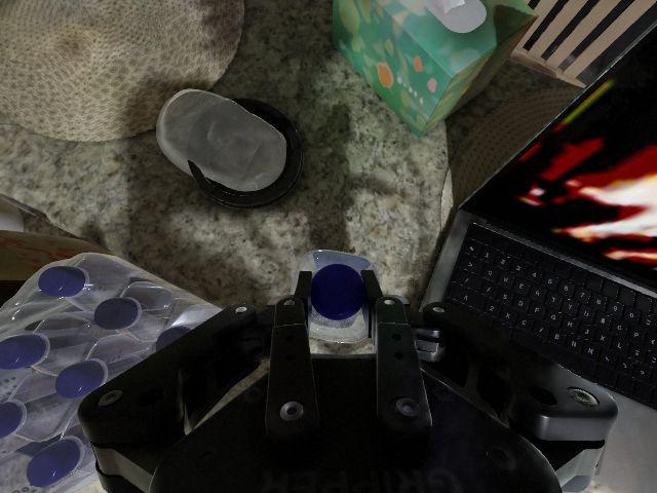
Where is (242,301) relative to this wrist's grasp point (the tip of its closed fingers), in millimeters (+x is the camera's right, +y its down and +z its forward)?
(-105, 41, 160)

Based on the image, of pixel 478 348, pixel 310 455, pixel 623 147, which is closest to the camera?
pixel 310 455

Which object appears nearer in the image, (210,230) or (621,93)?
(621,93)

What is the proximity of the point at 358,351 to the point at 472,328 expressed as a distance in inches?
9.22

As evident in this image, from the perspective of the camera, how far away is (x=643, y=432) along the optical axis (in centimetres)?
28.7

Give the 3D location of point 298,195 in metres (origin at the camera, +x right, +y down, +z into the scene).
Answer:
(-0.038, -0.064, 0.347)

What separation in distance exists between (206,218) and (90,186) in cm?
15.5

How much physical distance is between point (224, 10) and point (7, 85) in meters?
0.31

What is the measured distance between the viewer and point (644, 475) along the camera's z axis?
0.28 meters

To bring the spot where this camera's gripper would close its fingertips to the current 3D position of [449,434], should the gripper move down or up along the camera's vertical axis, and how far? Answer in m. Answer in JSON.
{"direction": "down", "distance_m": 0.019}

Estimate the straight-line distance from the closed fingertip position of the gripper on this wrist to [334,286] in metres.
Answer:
0.02

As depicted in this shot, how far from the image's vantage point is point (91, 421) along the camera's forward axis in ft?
0.21

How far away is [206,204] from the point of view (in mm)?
345

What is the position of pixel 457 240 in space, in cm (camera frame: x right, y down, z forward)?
(15.0, -0.7, 32.2)

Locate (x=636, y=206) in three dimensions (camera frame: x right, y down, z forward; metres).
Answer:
(0.264, -0.034, 0.237)

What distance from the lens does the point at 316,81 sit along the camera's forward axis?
377mm

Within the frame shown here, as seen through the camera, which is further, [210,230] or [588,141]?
[210,230]

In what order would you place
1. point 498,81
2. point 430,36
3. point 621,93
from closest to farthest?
1. point 621,93
2. point 430,36
3. point 498,81

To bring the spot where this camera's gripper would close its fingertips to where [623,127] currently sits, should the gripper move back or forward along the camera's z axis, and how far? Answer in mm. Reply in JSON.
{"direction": "forward", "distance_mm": 27}

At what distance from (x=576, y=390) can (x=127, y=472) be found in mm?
114

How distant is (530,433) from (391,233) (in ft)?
0.92

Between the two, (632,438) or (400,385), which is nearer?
(400,385)

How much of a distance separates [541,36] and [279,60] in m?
0.62

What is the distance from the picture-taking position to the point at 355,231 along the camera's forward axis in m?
0.34

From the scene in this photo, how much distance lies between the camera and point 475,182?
348 mm

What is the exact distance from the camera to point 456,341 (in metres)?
0.11

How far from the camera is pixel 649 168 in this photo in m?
0.21
